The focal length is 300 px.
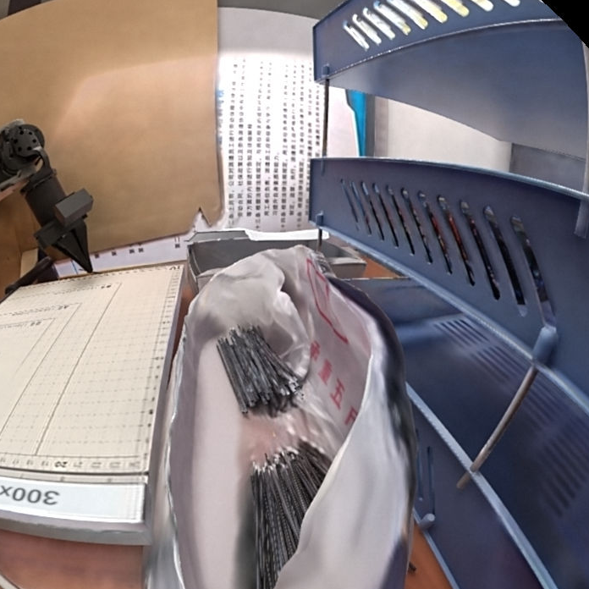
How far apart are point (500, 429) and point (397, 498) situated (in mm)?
61

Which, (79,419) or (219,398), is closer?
(79,419)

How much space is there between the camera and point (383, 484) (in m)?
0.063

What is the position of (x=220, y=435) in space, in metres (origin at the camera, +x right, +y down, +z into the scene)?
(-0.047, 0.091, 0.176)

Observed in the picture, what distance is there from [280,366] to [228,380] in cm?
4.3

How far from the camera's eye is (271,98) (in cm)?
44.9

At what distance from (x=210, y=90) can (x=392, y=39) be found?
0.382 metres

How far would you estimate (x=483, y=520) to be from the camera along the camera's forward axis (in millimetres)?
87

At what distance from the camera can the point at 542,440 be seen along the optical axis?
6.68 inches

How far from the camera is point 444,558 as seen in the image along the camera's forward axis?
0.328 ft

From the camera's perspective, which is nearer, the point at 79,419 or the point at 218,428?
the point at 79,419

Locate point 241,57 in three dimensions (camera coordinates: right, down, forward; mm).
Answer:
(-71, -406, 400)

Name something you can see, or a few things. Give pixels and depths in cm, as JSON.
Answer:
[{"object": "blue file tray rack", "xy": [519, 510], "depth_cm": 11.8}, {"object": "cream paper cutter board", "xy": [59, 429], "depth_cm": 11.3}]

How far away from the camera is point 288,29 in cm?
40.1

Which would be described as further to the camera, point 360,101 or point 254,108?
point 360,101

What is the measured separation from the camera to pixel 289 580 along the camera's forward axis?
0.058 m

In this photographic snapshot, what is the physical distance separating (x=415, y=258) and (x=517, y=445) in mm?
172

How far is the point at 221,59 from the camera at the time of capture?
1.282 feet
